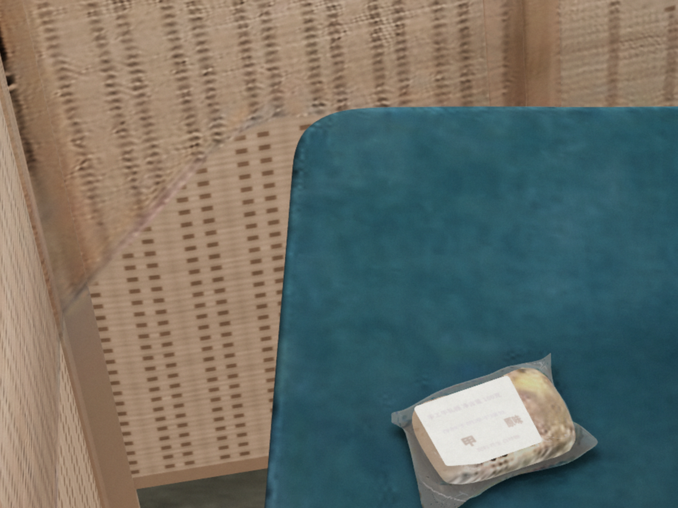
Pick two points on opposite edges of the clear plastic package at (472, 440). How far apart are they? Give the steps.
Physical size ~ 12.9 cm
Endpoints: (413, 466), (564, 400)
Size in pixels = sqrt((564 - 413)**2 + (466 - 400)**2) = 165 px
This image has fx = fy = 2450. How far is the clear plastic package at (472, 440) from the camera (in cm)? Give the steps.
Depth = focal length * physical size / size in pixels = 2450 * 12.9 / 165 = 191.5 cm
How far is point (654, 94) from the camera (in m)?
2.34
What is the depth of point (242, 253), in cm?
242.0
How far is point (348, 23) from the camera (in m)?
2.17
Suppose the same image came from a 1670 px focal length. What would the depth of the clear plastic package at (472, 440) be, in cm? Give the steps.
Depth = focal length * physical size / size in pixels = 1670 * 12.9 / 165 = 130.6 cm
